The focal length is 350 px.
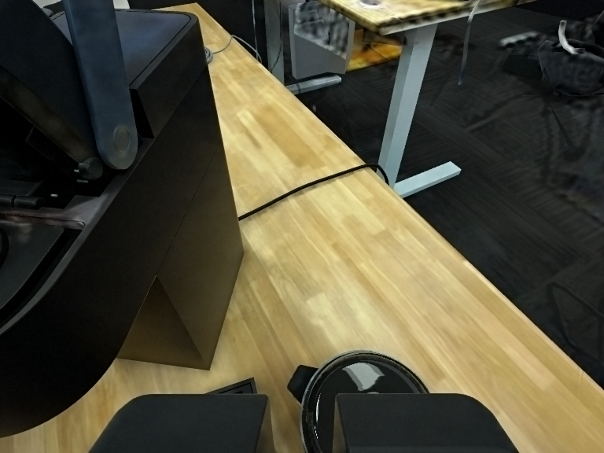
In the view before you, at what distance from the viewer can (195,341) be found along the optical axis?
1.122 feet

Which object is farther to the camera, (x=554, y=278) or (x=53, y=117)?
(x=554, y=278)

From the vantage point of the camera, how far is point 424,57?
112.1cm

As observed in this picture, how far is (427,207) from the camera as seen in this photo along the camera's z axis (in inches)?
63.24

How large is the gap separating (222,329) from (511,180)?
175.5 cm

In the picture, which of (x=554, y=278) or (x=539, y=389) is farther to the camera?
(x=554, y=278)

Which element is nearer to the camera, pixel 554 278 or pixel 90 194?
pixel 90 194

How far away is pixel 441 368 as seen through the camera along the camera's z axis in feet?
1.317

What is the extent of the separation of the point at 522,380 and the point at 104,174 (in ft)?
1.493

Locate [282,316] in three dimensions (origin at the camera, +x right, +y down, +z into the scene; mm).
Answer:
(-24, 114, 444)

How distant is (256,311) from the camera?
0.448 metres

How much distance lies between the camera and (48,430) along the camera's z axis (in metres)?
0.359

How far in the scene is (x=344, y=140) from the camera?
6.392 feet

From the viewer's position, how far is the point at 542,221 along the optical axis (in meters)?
1.550

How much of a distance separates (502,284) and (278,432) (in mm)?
1254

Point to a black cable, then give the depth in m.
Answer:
(345, 172), 0.618 m

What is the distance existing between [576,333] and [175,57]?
4.891ft

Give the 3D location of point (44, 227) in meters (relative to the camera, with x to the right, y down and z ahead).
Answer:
(-0.132, 0.001, 0.180)
